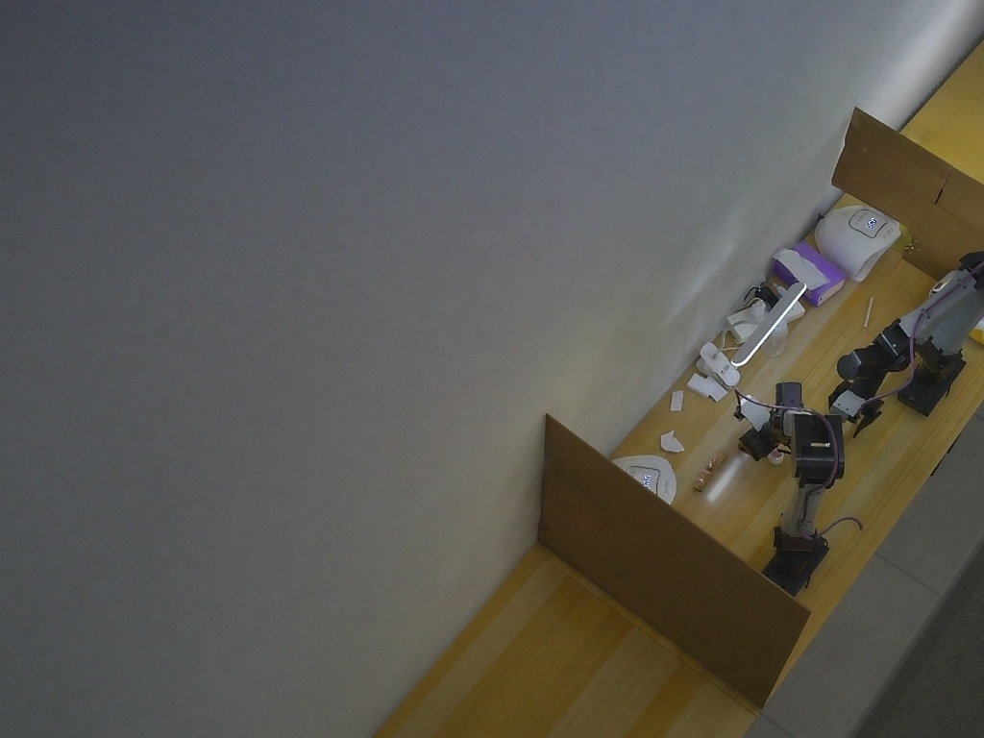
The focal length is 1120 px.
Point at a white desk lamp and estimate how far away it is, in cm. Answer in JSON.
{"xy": [726, 373], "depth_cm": 272.9}
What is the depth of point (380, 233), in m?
1.355
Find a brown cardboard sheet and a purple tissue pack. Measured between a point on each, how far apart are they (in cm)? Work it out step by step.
Brown cardboard sheet: at (711, 595), depth ≈ 213.8 cm
Purple tissue pack: at (799, 258), depth ≈ 286.4 cm
Offset across the image ≈ 80.4 cm
Depth offset = 286.4 − 213.8 = 72.6 cm
Straight-line distance = √(offset across the image² + depth offset²) = √(80.4² + 72.6²) = 108.3 cm
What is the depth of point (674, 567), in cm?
217.5
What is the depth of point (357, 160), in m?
1.242
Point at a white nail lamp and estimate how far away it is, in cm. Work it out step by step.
Location: (857, 248)
Edges: (829, 213), (880, 256)
Size in the image = √((880 − 829)² + (256 − 213)²) = 67 px
Actual size ≈ 17.3 cm
Depth = focal length × actual size / size in the image = 1120 × 17.3 / 67 = 289.2 cm
